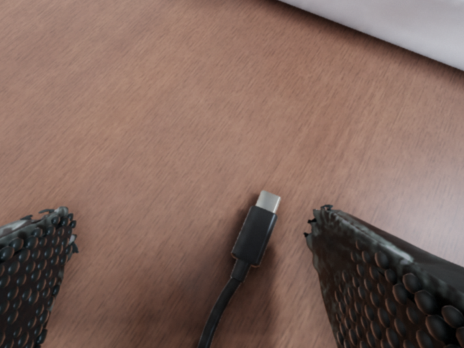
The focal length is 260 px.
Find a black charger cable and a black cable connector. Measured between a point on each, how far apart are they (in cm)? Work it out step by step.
Black charger cable: at (204, 338), depth ~ 8.8 cm
Black cable connector: at (256, 217), depth ~ 10.0 cm
Gap across the image ~ 4.3 cm
Depth gap = 10.0 - 8.8 = 1.2 cm
Straight-line distance = sqrt(gap across the image**2 + depth gap**2) = sqrt(4.3**2 + 1.2**2) = 4.5 cm
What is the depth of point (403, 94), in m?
0.128
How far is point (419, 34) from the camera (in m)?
0.128
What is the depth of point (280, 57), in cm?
13.8
